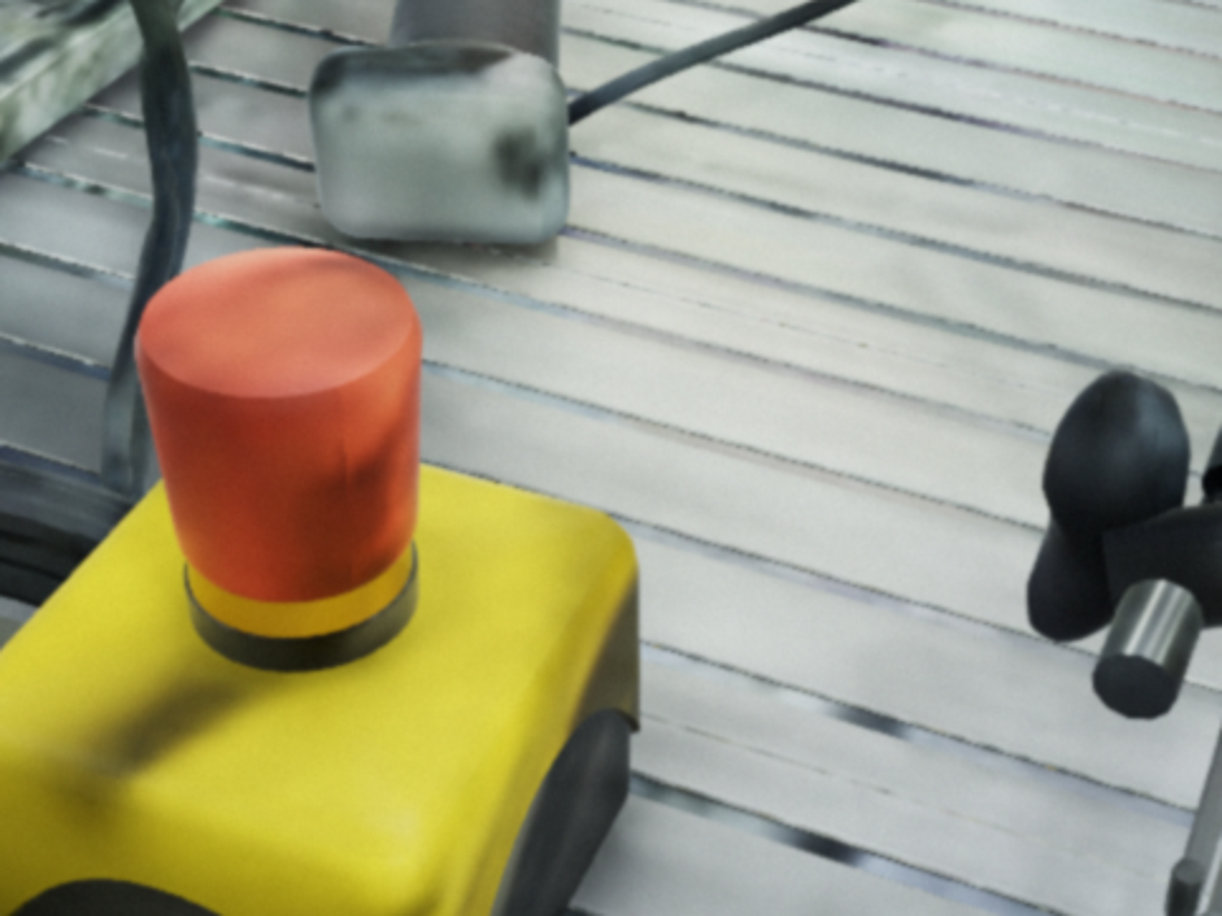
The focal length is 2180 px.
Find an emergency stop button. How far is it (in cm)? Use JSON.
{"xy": [368, 783], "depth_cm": 26.9}
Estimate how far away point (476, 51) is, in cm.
46.0
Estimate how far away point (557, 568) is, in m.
0.30
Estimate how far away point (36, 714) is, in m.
0.28
